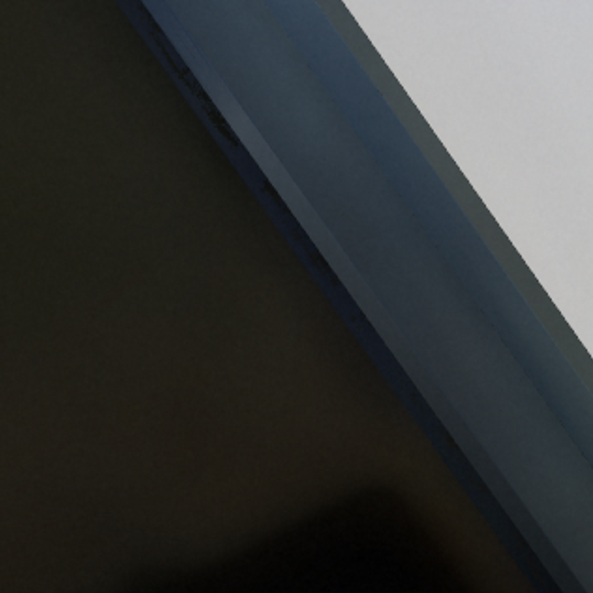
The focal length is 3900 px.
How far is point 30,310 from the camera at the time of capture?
347.8cm

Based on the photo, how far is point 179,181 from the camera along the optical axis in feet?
10.98

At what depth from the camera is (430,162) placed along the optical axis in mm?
3168

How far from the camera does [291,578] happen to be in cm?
350.4

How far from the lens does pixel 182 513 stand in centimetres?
351.8

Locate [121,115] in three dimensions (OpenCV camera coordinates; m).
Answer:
(-0.150, -0.155, 3.339)

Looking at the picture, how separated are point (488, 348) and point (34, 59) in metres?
0.48

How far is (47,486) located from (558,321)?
58.7cm

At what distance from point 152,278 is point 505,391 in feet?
1.24

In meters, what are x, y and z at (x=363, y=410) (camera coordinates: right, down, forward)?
(0.058, 0.099, 3.384)

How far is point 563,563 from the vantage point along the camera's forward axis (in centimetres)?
316.1

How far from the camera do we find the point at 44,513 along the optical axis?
358.3cm

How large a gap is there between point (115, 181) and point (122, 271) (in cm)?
8.9

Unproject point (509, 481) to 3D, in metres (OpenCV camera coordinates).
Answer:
(0.172, 0.149, 3.146)

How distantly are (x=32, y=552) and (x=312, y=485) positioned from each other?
31.5 cm

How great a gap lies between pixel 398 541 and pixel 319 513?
0.08 m

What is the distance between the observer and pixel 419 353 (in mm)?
3124

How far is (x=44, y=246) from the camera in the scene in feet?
11.28
